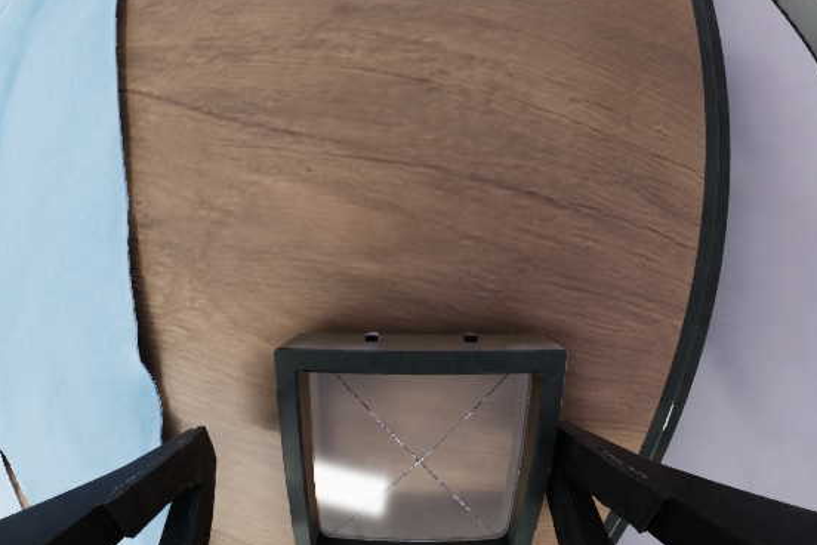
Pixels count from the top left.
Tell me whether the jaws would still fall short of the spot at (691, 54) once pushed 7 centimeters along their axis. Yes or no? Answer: no
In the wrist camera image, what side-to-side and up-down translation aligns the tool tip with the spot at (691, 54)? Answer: 12.0 centimeters to the right, then 12.9 centimeters up
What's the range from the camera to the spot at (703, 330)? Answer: approximately 13.2 centimeters
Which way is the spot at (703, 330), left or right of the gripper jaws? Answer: right
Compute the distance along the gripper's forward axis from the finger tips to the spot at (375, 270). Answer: approximately 2.5 centimeters
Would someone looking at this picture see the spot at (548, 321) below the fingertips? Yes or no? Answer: no
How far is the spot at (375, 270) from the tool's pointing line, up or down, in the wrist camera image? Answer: 4.2 centimeters up
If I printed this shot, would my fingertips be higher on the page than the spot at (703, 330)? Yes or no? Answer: no
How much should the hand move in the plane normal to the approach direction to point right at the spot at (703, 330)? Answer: 15.9 centimeters to the right, then 1.0 centimeters up
